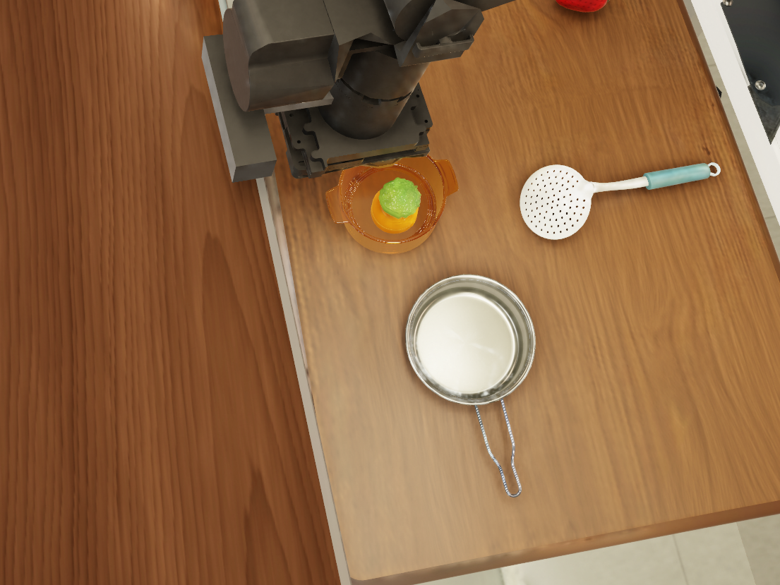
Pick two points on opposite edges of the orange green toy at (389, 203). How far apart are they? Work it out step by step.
Physical size ≈ 3.7 cm
Opposite edges: (373, 199), (417, 211)
Size in the image = √((417 − 373)² + (211 − 199)²) = 46 px
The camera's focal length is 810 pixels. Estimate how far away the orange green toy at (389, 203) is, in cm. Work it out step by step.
Distance = focal length × physical size ÷ size in the image = 810 × 3.7 ÷ 46 = 65.2 cm
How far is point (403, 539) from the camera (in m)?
0.58
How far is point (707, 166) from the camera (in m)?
0.66
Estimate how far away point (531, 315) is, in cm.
63.2
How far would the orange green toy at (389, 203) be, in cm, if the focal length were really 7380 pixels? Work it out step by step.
Distance = focal length × physical size ÷ size in the image = 7380 × 3.7 ÷ 46 = 593.6 cm
